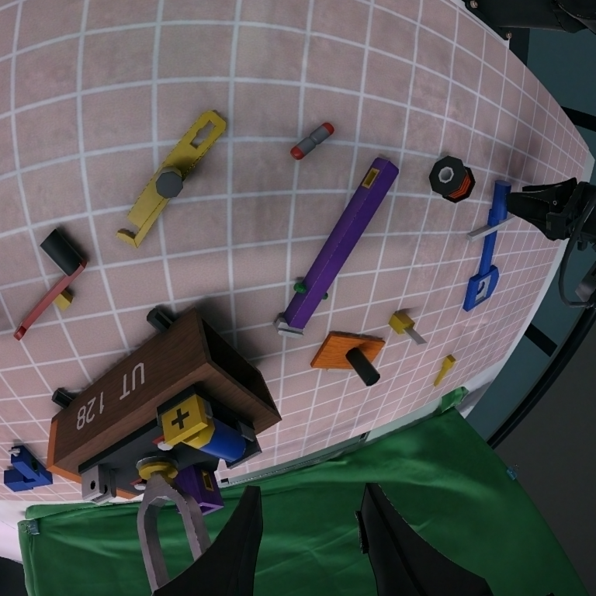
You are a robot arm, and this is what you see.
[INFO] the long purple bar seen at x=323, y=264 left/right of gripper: Right
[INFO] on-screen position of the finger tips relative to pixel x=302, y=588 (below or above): Above
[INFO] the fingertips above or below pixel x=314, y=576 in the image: Above
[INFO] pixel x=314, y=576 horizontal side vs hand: Right
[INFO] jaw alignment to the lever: Left by 15.9 cm, up by 10.8 cm
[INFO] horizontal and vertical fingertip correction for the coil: Right by 13.1 cm, up by 17.8 cm
